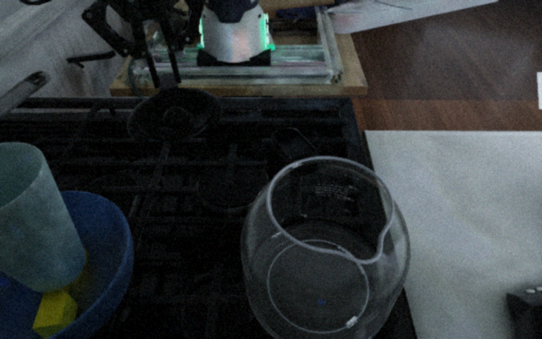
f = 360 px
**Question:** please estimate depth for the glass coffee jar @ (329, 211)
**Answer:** 15.9 inches

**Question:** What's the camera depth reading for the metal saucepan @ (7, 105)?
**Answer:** 17.6 inches

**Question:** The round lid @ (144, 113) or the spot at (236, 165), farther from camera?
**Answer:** the spot at (236, 165)

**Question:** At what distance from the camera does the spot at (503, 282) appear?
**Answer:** 16.1 inches

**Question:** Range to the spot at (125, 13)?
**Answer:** 15.2 inches

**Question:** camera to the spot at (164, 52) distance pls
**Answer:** 34.4 inches

